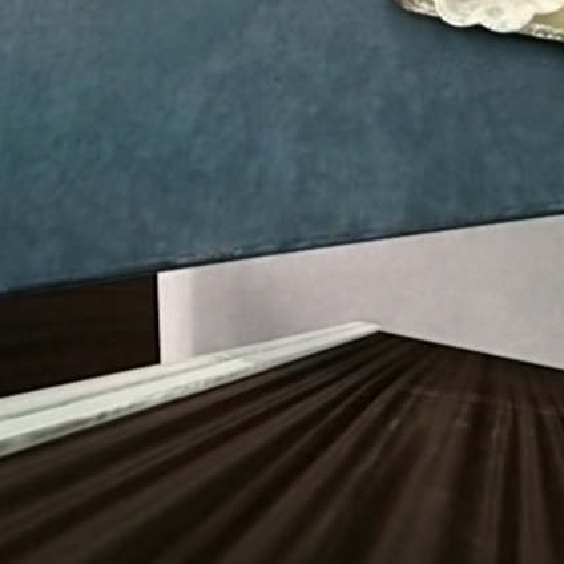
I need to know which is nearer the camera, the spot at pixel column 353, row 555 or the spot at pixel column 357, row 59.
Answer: The spot at pixel column 353, row 555.
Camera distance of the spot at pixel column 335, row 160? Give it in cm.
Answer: 49 cm.
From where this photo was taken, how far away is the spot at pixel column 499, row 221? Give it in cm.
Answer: 44 cm.
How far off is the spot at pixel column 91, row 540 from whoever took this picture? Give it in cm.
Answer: 29 cm.
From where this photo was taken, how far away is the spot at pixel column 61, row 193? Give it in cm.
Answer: 60 cm.
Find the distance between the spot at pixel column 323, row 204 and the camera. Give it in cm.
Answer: 50 cm.
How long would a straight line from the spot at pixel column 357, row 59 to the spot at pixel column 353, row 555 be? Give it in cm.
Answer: 39 cm.
